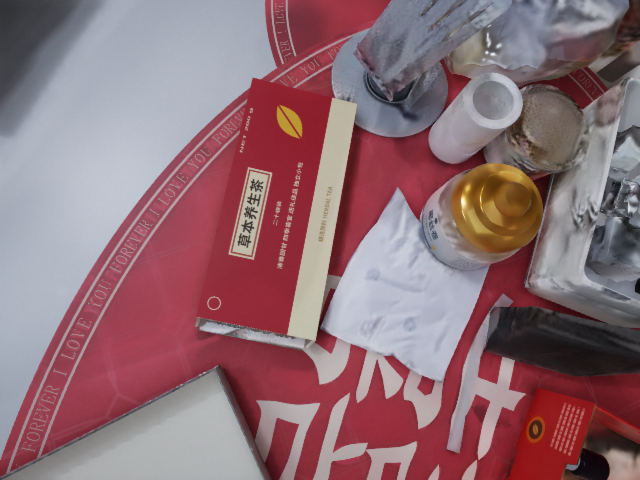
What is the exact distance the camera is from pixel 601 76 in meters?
0.655

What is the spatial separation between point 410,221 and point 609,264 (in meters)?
0.200

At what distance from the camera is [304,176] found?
0.462m

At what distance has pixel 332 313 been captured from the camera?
0.457 meters

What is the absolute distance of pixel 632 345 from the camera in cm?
40.6

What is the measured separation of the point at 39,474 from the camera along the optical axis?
1.300 feet

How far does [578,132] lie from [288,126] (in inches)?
13.15

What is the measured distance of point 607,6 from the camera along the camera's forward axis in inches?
18.76

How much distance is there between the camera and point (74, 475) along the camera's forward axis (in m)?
0.400

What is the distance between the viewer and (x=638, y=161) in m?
0.432

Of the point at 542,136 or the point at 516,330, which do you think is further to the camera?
the point at 542,136

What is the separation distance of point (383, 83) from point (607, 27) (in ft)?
0.952

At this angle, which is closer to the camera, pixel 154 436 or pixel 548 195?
pixel 154 436

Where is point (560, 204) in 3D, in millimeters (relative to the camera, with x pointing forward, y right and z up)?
(483, 284, 42)

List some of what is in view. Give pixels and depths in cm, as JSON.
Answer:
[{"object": "grey stand", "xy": [408, 66], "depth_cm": 39.8}, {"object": "black flat packet", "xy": [531, 343], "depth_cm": 41.9}, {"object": "flat red box", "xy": [261, 277], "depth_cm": 43.6}, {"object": "jar", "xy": [455, 254], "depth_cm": 44.4}, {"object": "white cloth", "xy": [393, 310], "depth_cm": 46.6}, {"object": "white paper roll", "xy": [484, 121], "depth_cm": 41.7}]

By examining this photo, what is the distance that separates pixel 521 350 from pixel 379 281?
167 millimetres

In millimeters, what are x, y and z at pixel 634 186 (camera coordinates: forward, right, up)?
(423, 325, 55)

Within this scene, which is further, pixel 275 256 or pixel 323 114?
pixel 323 114
